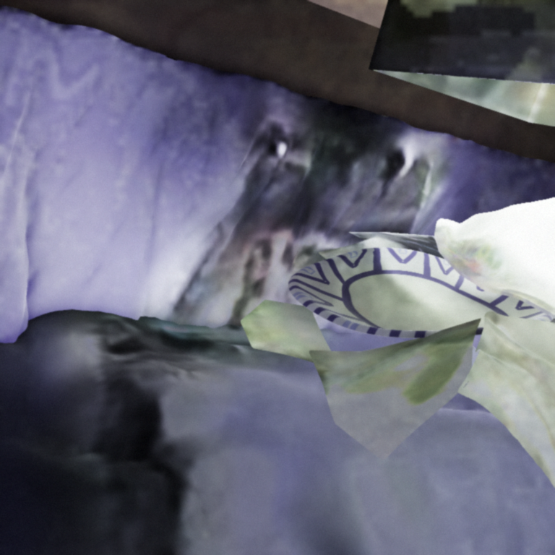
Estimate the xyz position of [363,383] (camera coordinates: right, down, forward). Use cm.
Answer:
(3.8, 4.7, 21.6)

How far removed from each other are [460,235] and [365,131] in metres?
0.162

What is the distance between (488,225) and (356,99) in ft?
0.659

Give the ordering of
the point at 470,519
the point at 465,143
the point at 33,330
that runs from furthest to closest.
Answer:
the point at 465,143, the point at 33,330, the point at 470,519

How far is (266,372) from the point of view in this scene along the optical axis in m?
0.357

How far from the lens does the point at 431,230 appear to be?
0.480m

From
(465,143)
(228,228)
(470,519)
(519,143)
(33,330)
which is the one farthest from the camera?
(519,143)

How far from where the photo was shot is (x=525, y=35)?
0.206m

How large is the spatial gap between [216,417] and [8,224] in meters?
0.174

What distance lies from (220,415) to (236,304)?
0.141 metres

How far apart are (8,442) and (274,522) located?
137mm

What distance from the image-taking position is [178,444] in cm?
26.7

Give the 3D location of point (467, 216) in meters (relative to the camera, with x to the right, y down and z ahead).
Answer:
(0.193, -0.062, 0.492)

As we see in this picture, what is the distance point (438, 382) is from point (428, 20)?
19.3 cm

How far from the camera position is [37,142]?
12.22 inches

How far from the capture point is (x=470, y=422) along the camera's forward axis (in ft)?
1.057

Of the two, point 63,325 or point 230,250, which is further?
point 230,250

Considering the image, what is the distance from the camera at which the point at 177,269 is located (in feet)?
1.249

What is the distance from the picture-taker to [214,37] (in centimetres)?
35.5

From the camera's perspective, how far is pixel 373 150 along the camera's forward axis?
0.419 meters

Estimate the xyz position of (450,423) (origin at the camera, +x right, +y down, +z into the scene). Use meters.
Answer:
(0.114, 0.096, 0.318)

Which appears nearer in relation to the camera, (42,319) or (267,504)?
(267,504)

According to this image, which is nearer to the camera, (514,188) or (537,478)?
(537,478)
